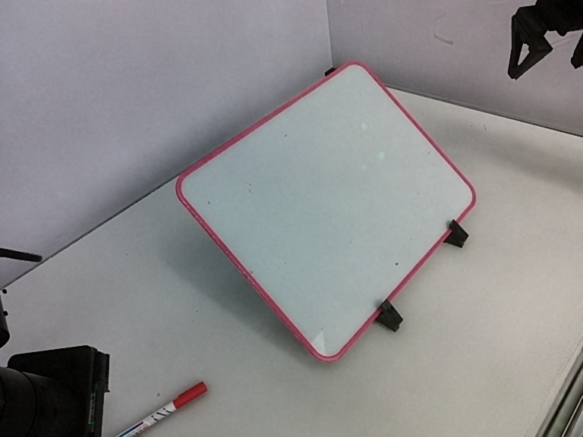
(1) Is the white marker at (146, 422) out past 90 cm from the camera? (yes/no)
Solution: no
(2) What's the camera depth reading for the whiteboard stand at (392, 318)? Tell me briefly.
Solution: 49.9 cm from the camera.
(3) depth from camera for the point at (76, 315)
Tell me briefly.
Solution: Depth: 62.3 cm.
(4) Depth ordering question: the point at (73, 98) in front of the point at (270, 39) relative to the camera? (yes/no)
Solution: yes
